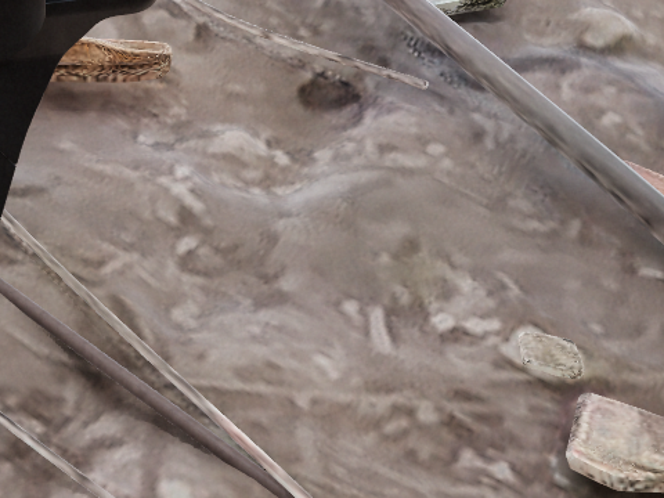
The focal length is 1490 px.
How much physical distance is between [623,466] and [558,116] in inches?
7.24

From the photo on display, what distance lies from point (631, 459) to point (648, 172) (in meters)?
0.180

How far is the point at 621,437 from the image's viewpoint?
1.309 ft

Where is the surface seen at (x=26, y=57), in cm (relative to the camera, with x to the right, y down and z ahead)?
(-4.8, -3.0, 23.3)

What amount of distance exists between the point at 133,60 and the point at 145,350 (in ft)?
0.746

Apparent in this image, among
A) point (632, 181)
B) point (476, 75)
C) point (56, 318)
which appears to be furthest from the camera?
point (476, 75)

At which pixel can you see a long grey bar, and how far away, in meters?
(655, 217), 0.491 meters

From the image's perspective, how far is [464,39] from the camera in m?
0.591

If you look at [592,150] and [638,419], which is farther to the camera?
[592,150]

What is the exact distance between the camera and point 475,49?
1.918 feet

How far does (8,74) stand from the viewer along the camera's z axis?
236 millimetres

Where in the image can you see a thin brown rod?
(205, 440)

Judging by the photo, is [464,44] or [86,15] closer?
[86,15]

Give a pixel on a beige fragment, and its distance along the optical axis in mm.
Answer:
[642, 446], 396 mm

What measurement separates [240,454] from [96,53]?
0.878ft

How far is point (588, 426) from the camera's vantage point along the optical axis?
0.402 meters

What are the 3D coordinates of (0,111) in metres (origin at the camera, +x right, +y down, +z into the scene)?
(-0.053, -0.022, 0.241)

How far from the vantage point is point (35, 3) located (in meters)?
0.169

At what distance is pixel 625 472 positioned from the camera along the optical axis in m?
0.387

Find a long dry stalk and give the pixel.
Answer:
[184,388]

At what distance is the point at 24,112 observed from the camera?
0.795 ft
